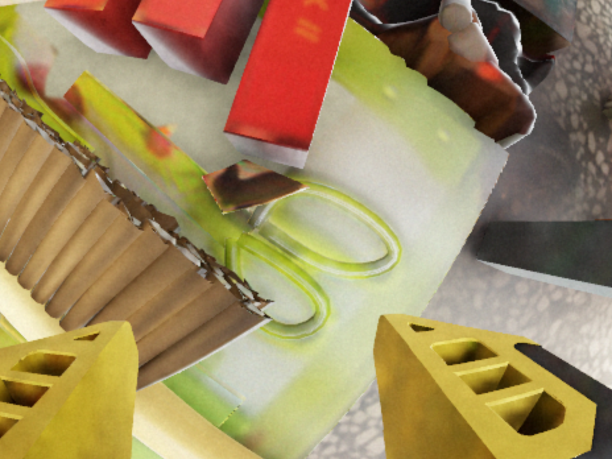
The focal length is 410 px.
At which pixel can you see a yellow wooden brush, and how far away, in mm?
[87, 243], 140 mm

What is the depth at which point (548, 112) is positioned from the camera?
0.411 metres

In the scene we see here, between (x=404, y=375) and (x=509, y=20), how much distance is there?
216 millimetres

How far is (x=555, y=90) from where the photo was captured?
16.18 inches

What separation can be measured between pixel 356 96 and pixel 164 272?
111mm

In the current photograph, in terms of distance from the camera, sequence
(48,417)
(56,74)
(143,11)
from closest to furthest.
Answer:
(48,417)
(143,11)
(56,74)

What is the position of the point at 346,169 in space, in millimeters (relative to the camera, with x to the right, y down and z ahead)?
(18, -26, 178)

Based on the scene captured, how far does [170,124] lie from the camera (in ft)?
0.570

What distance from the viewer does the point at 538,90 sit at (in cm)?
41.0

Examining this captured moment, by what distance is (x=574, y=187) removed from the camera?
415 millimetres

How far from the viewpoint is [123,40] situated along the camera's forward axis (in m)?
0.148

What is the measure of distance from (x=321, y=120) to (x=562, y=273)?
8.25 inches

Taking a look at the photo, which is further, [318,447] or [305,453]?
[318,447]

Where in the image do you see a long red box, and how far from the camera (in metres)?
(275, 111), 0.124 metres

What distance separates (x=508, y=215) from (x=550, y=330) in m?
0.150

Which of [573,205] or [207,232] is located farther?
[573,205]

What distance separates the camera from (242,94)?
0.124 m

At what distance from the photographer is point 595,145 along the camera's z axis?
1.362ft

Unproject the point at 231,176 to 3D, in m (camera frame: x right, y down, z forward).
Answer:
(-0.028, -0.020, 0.151)
